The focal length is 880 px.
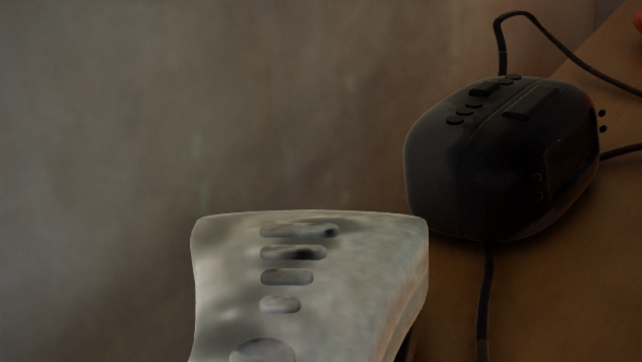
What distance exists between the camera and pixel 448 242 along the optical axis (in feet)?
1.098

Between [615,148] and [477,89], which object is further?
[615,148]

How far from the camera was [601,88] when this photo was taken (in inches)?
19.44

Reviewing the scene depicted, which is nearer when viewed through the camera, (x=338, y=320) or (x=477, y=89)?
(x=338, y=320)

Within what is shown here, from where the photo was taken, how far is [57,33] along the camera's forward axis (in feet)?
0.748

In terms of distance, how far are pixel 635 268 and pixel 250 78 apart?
0.152 m

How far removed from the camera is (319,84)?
0.368 metres

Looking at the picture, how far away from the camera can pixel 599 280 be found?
30.4 centimetres

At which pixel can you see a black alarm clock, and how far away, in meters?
(534, 152), 0.323 meters

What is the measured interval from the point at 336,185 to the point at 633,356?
0.549ft

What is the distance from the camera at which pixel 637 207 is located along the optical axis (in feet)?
1.163

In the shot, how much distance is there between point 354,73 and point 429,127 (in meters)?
0.069

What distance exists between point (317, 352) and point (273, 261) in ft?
0.135

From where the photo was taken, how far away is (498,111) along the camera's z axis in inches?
13.57

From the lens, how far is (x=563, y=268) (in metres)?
0.312

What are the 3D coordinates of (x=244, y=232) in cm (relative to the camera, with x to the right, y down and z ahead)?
(-2.1, 1.4, 24.0)

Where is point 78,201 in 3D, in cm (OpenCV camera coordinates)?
(-6.7, 0.6, 24.5)

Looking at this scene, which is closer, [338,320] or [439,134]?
[338,320]
